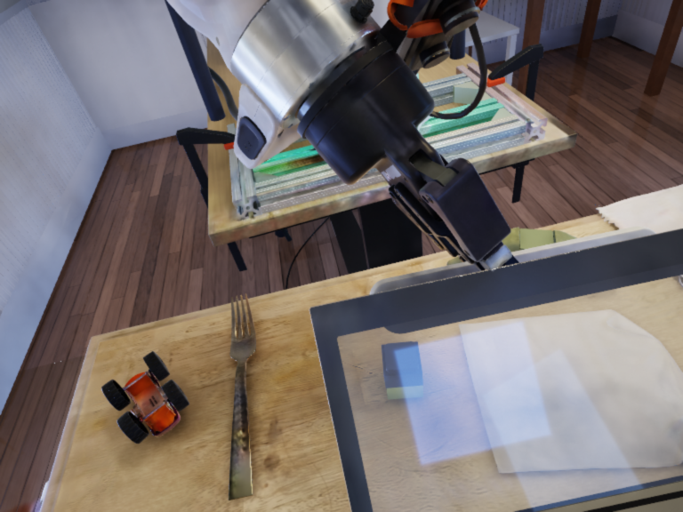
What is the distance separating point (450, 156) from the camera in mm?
714

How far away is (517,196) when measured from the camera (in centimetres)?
101.9

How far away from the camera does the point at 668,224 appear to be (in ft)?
1.612

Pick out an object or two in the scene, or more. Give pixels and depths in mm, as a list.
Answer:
- orange toy car (161, 417): 383 mm
- metal fork (238, 476): 362 mm

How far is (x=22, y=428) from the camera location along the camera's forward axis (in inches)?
59.48

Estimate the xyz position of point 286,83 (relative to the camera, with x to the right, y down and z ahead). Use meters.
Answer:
(-0.031, -0.098, 0.252)

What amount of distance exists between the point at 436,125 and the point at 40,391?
1678 millimetres

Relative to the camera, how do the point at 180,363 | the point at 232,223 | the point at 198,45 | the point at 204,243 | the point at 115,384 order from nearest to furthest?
the point at 115,384, the point at 180,363, the point at 232,223, the point at 198,45, the point at 204,243

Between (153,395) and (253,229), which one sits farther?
(253,229)

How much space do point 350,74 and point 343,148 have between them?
0.041 metres

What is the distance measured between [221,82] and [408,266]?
2.686 feet

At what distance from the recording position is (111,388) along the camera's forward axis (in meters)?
0.387

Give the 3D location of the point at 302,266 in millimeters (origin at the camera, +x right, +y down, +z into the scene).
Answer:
(-164, 43, 1883)

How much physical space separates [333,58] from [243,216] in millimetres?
484

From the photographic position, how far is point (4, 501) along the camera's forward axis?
1.334 meters

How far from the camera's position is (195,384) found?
1.433ft

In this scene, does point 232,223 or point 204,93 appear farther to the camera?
point 204,93

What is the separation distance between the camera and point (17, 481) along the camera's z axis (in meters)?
1.375
